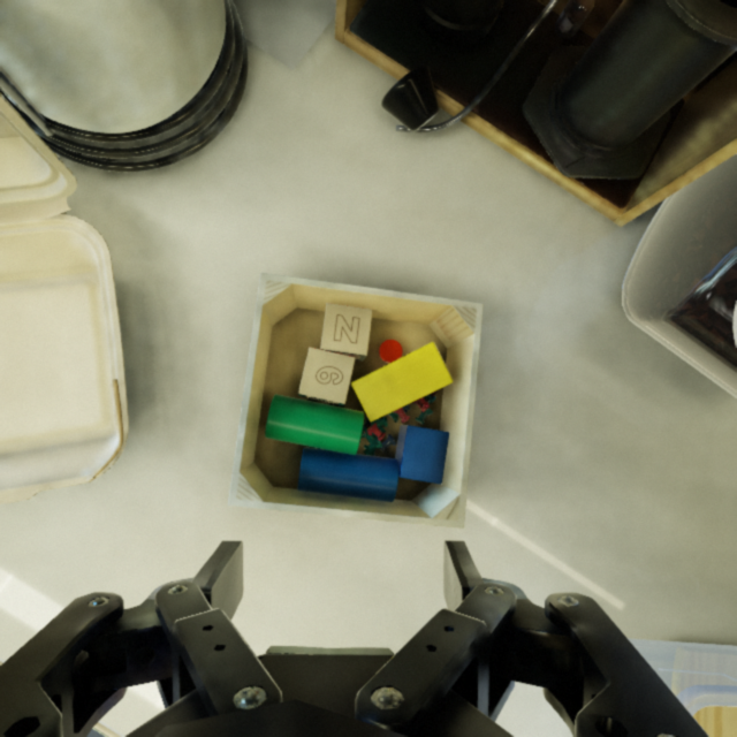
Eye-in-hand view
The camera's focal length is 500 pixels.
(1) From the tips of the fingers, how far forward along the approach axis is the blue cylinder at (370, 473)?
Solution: ~112 mm.
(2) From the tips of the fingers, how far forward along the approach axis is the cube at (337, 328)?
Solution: ~122 mm.
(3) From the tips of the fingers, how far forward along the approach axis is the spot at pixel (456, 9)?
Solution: ~143 mm.
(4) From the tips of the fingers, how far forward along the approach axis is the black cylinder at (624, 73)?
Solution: ~100 mm.
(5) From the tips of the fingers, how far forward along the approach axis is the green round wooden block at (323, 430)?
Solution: ~105 mm.
